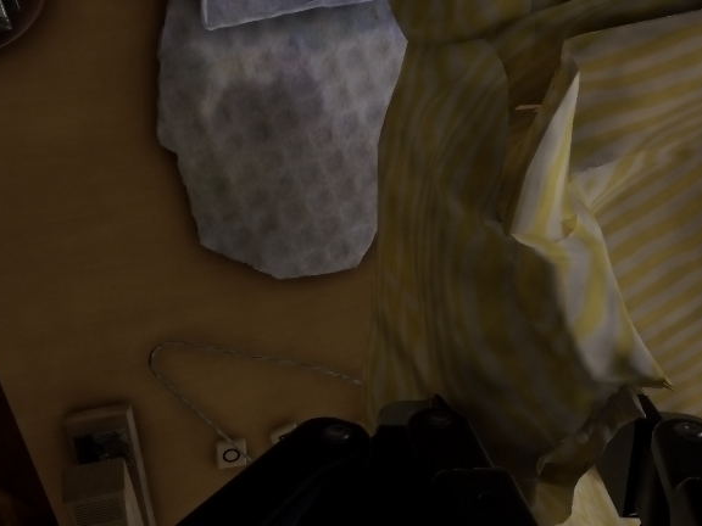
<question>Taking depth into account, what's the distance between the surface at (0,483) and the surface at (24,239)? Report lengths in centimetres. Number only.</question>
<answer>103.0</answer>
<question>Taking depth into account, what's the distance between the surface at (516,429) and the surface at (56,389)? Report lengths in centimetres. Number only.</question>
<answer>35.7</answer>
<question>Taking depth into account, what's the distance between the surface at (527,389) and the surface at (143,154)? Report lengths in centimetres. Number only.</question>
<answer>31.4</answer>
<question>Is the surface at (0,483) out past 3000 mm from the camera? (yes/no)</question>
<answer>no</answer>
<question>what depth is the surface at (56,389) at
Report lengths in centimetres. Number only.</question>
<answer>41.4</answer>
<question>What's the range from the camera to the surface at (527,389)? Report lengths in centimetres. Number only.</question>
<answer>11.3</answer>
